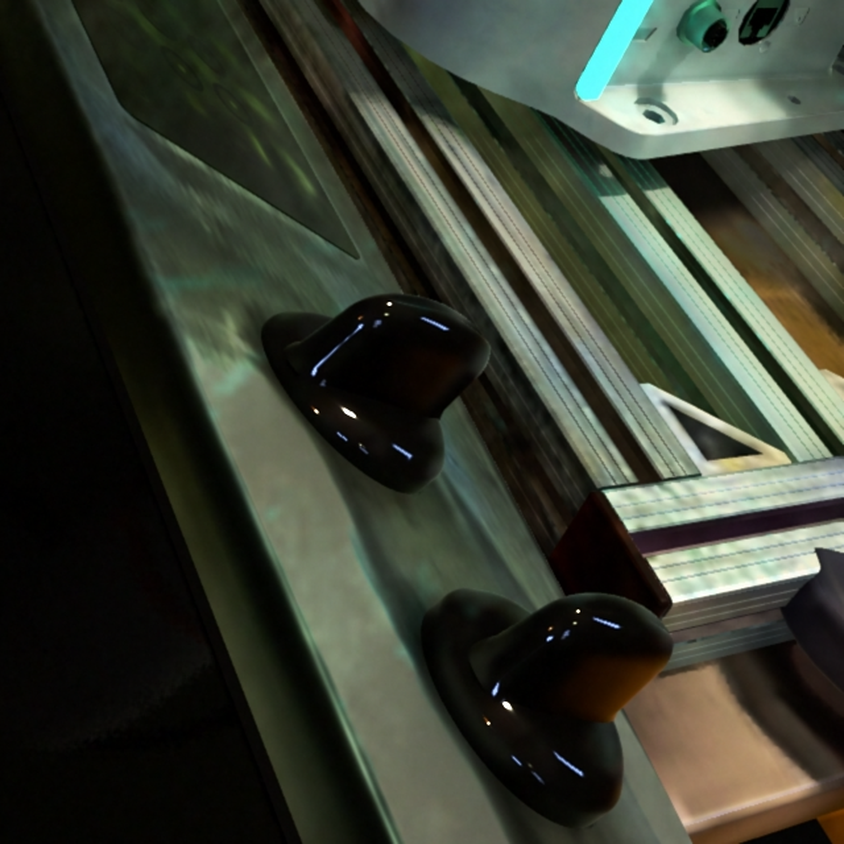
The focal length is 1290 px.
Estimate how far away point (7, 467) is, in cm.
19.7
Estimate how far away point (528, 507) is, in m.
0.37
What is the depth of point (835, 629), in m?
0.34
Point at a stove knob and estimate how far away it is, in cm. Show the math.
Position in the image: (518, 670)
Endpoints: (495, 777), (561, 598)
Span in the image = √((561 - 495)² + (777 - 598)²) = 191 px
Real span ≈ 3.0 cm
Distance = focal length × real span / span in the image = 1290 × 3.0 / 191 = 20.3 cm
